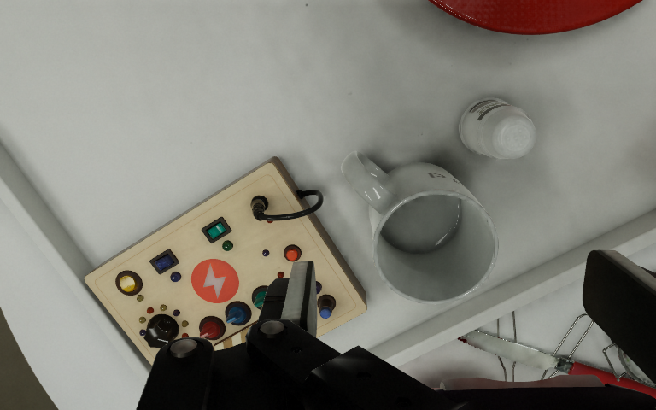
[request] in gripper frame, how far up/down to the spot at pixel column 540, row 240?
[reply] 0.086 meters down
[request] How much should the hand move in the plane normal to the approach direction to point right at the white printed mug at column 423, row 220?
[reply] 0.039 meters right and 0.067 meters down
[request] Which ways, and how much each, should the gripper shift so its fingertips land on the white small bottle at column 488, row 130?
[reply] 0.070 meters right, 0.017 meters up and 0.181 meters forward
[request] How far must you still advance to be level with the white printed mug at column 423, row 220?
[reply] 0.232 meters
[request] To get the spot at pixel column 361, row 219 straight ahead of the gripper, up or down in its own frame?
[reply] Down
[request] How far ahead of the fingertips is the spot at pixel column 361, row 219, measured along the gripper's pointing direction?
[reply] 0.240 meters
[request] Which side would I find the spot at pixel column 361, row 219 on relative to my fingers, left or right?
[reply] Left
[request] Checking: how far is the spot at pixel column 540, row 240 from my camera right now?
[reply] 0.416 meters
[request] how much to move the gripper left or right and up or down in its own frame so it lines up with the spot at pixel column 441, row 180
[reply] 0.038 meters right and 0.016 meters down
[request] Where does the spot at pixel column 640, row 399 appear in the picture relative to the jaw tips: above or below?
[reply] Below
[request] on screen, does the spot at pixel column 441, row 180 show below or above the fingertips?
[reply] Above
